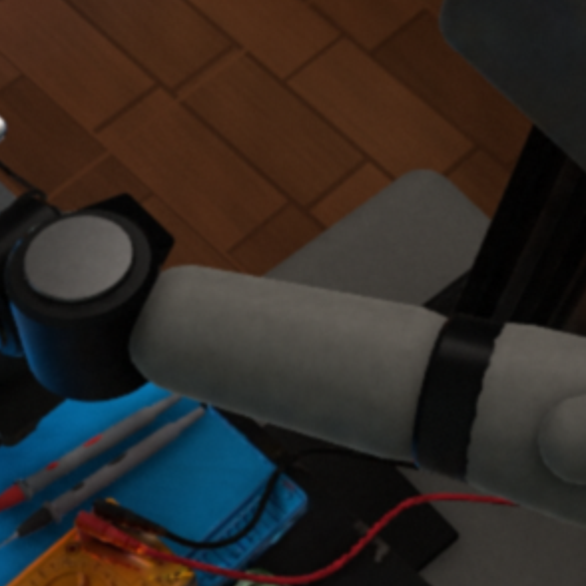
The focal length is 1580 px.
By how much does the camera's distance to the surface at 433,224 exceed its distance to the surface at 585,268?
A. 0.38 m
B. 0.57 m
A
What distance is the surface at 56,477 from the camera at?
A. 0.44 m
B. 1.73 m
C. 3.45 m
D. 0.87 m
D
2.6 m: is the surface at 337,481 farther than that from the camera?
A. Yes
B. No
B
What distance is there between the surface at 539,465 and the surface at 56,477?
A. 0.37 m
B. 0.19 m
A
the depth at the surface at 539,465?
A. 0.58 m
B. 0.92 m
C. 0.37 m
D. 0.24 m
A
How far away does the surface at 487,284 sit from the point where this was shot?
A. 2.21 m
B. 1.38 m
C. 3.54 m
B
